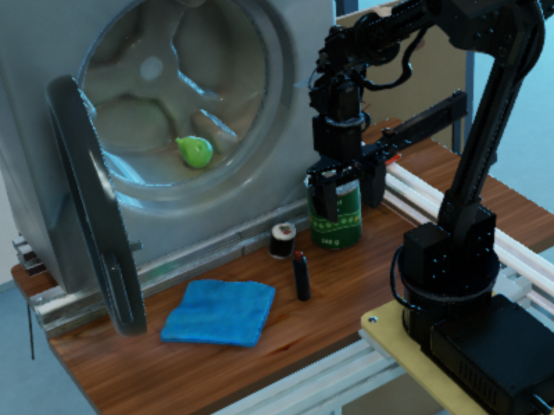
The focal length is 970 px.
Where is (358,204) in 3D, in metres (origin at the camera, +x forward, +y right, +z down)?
(1.182, 0.100, -0.003)

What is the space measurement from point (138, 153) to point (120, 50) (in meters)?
0.13

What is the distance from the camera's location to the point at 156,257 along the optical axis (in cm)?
114.4

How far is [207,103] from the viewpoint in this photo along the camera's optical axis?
122.7cm

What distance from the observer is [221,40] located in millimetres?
1216

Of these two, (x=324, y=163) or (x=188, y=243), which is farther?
(x=188, y=243)

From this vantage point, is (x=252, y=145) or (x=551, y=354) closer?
(x=551, y=354)

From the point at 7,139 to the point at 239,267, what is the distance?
0.31 metres

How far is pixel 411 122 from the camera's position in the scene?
1.29 metres

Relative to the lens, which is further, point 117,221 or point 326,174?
point 326,174

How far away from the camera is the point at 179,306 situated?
1124 millimetres

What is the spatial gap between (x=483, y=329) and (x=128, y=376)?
0.39 m

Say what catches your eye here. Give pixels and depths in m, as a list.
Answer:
- blue cloth [249,311]: 1.104 m
- grey washing machine door [117,288]: 0.792 m

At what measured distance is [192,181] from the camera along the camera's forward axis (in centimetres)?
116.7

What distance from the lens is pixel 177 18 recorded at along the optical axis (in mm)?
1155

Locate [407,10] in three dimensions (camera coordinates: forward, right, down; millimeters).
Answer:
(847, 112, -169)

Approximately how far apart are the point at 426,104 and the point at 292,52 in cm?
47.1

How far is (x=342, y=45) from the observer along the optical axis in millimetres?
910
